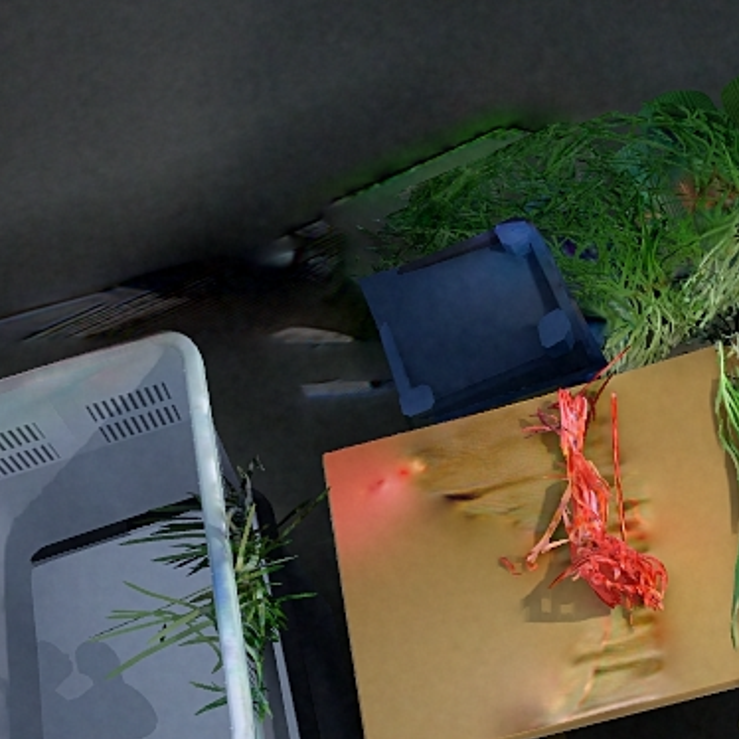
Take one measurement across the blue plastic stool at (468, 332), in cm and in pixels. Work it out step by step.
Actual span ≈ 31.0 cm
Opposite edges: (389, 365), (571, 291)
Apparent span = √((571 − 389)² + (365 − 291)²) = 196 px
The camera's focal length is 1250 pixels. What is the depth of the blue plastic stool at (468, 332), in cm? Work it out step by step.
Depth = focal length × actual span ÷ apparent span = 1250 × 31.0 ÷ 196 = 197.7 cm
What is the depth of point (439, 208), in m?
2.523
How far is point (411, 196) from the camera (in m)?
2.527
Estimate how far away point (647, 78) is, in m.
2.699
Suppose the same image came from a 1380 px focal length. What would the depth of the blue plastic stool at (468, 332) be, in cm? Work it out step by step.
Depth = focal length × actual span ÷ apparent span = 1380 × 31.0 ÷ 196 = 218.3 cm
